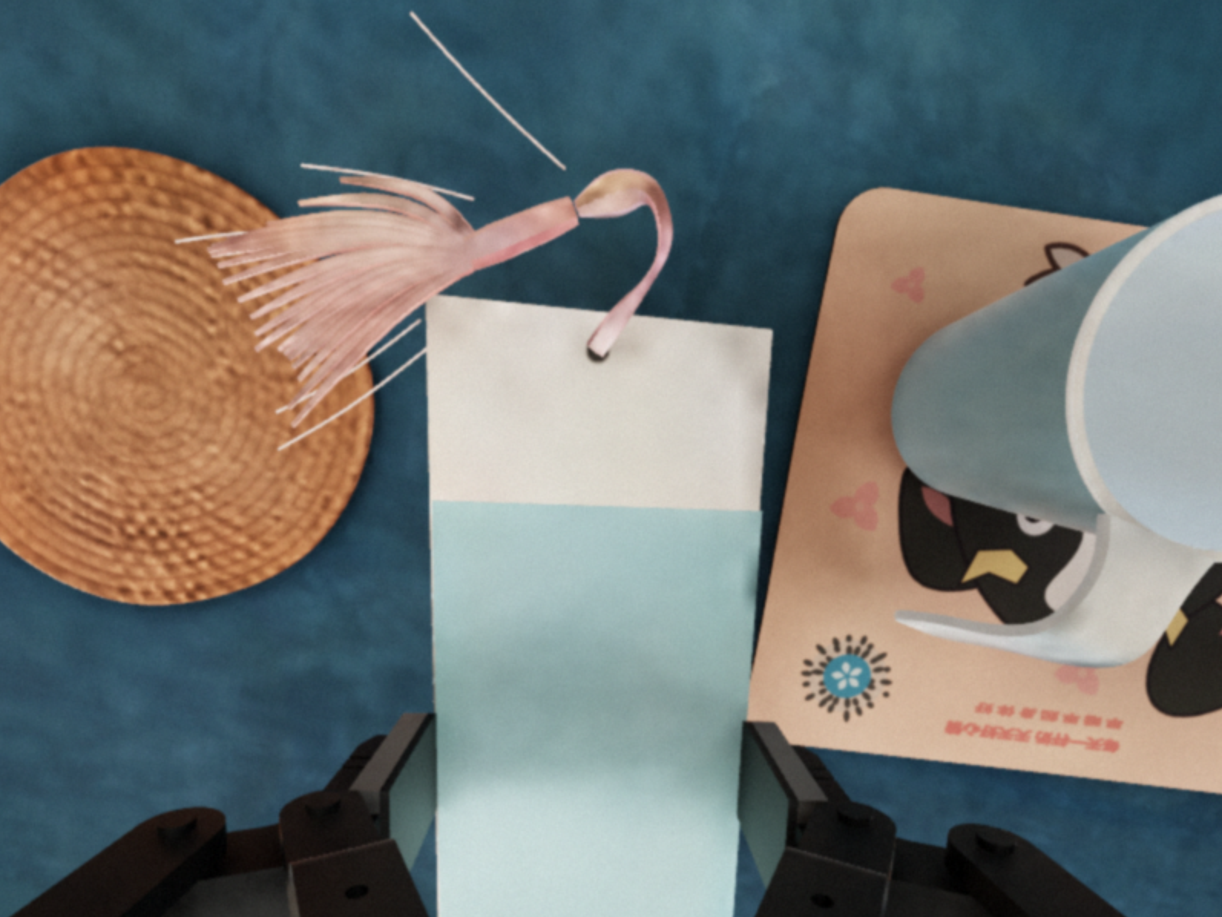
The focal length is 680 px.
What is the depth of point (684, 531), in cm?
13.8
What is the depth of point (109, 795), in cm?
26.4
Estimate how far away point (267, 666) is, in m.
0.257
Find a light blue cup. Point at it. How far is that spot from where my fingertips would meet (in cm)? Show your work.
Where the fingertips would meet: at (588, 761), depth ≈ 14.8 cm
Light blue cup: at (1204, 365), depth ≈ 18.8 cm
Ahead = object depth - fingertip depth = 18.8 - 14.8 = 4.0 cm
Right of the fingertips ≈ 17.0 cm
Down from the fingertips ≈ -9.7 cm
Distance = √(ahead² + right² + down²) = √(4.0² + 17.0² + (-9.7)²) = 20.0 cm
